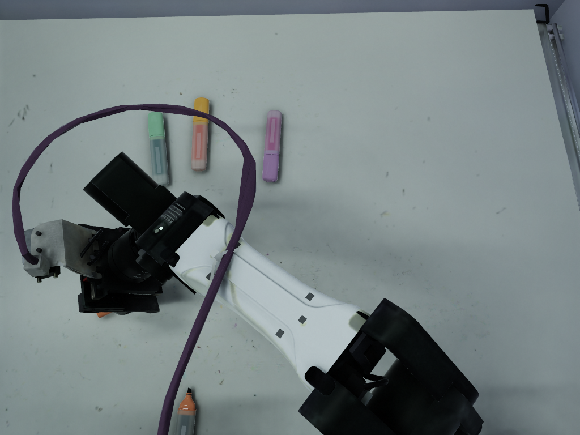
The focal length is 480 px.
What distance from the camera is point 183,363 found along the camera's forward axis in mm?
326

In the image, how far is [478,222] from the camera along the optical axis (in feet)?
2.38

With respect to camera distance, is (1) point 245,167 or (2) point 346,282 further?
(2) point 346,282

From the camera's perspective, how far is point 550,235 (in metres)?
0.72

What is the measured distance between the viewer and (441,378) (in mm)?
322

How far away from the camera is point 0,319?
0.67 m

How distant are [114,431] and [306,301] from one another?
1.432 ft

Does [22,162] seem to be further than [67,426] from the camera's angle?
Yes

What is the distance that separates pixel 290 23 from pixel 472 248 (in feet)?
1.57

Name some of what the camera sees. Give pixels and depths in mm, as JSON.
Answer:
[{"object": "pinkish pen", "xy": [199, 131], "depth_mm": 739}, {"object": "pink purple pen", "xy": [271, 137], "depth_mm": 740}, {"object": "green pen cap", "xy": [155, 116], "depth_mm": 742}, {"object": "purple pen cap", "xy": [269, 174], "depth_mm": 719}, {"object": "grey green pen", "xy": [160, 166], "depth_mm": 721}]

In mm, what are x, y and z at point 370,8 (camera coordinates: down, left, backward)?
(-371, -144, -852)

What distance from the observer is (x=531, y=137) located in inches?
30.34

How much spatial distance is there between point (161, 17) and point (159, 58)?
0.270 feet

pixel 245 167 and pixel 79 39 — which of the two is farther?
pixel 79 39

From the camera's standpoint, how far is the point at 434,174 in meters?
0.75

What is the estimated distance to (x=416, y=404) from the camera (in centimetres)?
32.9

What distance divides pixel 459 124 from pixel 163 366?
1.910ft

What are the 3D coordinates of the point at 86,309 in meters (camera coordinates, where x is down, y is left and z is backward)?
(0.101, 0.224, -0.528)
